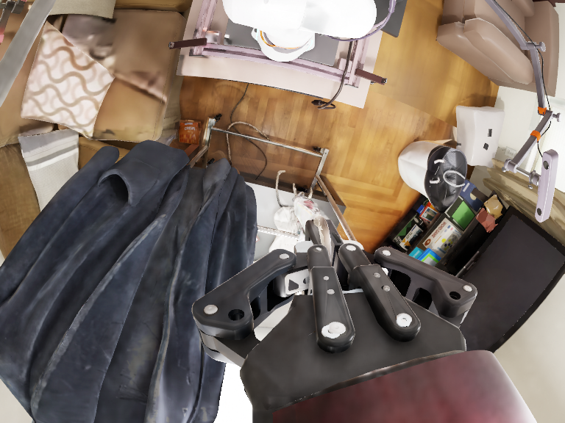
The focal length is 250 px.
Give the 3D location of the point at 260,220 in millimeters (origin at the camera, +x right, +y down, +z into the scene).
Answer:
(-109, 46, 1232)

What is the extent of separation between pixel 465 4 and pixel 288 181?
1727 millimetres

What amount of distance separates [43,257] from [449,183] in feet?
5.740

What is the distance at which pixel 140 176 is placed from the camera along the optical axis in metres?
0.548

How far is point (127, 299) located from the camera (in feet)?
1.129

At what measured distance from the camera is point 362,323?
0.261 feet

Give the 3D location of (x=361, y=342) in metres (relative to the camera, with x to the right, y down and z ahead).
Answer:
(0.027, 0.044, 0.072)

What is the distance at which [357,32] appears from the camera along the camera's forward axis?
12.39 inches

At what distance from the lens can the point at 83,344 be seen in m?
0.226

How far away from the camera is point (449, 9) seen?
96.1cm

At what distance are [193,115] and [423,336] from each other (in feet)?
5.133

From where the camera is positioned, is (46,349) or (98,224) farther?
(98,224)

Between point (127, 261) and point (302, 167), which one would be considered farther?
point (302, 167)

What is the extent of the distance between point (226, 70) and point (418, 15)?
4.905 feet

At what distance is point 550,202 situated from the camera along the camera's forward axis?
0.310 metres

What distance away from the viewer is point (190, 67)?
639 millimetres

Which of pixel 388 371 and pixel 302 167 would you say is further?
pixel 302 167
